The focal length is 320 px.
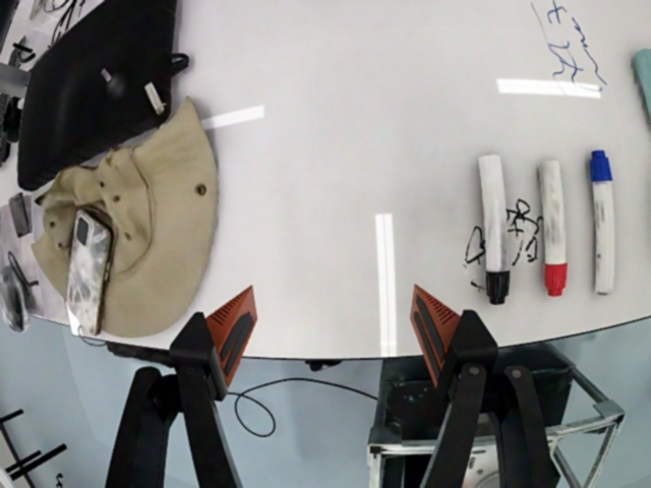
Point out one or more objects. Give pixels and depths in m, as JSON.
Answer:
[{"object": "black-capped marker", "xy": [499, 259], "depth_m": 0.215}, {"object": "blue-capped marker", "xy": [602, 221], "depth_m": 0.193}, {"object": "black laptop sleeve", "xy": [86, 98], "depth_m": 0.257}, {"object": "red-capped marker", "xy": [555, 267], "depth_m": 0.204}, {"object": "smartphone", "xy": [94, 255], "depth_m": 0.313}, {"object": "beige hat", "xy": [162, 216], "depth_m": 0.298}]

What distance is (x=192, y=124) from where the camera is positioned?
0.263 m

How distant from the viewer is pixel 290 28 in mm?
262

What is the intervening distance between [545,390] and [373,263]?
762 millimetres

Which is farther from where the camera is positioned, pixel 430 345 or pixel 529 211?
pixel 529 211

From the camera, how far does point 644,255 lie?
0.635 ft

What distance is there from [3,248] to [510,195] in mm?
998

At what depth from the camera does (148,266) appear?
0.311 meters

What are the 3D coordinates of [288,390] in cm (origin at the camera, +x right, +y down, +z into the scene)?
(-14.5, 57.6, 113.8)

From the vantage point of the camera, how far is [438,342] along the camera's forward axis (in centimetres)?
13.7

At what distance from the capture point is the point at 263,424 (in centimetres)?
117.9

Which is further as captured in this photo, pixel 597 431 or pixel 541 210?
pixel 597 431

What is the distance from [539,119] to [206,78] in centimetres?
32.7

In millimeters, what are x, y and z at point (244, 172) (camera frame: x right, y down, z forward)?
(-75, -67, 281)

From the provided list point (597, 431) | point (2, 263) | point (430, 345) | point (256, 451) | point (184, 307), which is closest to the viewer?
point (430, 345)

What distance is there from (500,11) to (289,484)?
1.705 meters

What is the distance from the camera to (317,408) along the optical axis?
1114mm

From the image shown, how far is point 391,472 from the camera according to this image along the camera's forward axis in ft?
2.445
